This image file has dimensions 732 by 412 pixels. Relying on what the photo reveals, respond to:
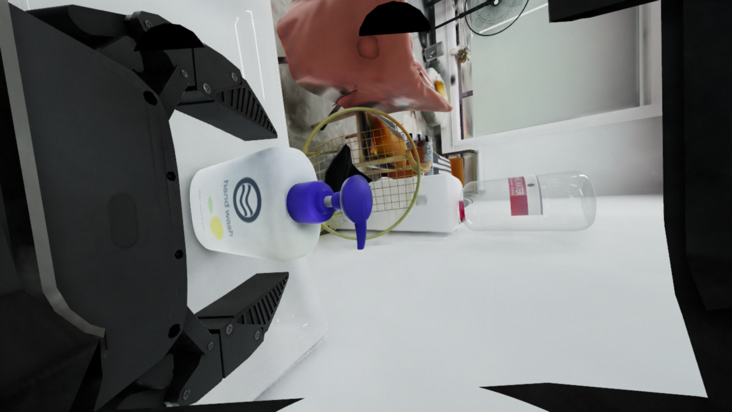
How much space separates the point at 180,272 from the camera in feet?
0.219

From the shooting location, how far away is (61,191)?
0.043m

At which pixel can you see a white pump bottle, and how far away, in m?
(225,214), 0.185 m

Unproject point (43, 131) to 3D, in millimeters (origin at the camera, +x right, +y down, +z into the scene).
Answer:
(-62, -14, 41)

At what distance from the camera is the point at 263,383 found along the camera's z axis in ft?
0.789

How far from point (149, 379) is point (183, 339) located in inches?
0.53

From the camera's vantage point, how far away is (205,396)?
0.700ft

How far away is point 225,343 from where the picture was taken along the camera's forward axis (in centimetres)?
10.3

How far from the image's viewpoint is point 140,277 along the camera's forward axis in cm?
5.6

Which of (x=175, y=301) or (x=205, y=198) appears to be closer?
(x=175, y=301)

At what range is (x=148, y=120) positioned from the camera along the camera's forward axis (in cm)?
6.0

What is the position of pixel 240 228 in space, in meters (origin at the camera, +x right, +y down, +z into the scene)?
(-0.102, 0.018, 0.174)

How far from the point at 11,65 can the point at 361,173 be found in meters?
1.014

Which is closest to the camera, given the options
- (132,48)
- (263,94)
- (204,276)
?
(132,48)

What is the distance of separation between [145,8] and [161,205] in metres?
0.288

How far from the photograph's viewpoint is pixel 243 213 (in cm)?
16.9

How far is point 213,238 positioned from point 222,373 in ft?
0.463

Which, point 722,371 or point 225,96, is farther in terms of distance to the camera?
point 225,96
